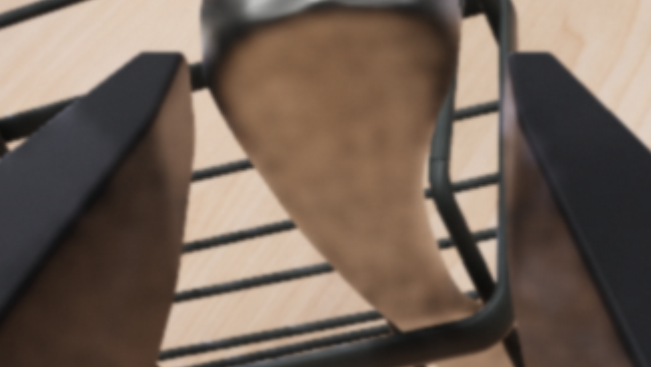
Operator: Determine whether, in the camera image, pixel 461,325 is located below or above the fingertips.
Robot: below
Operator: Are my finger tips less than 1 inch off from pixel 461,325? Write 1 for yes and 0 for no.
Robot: 0
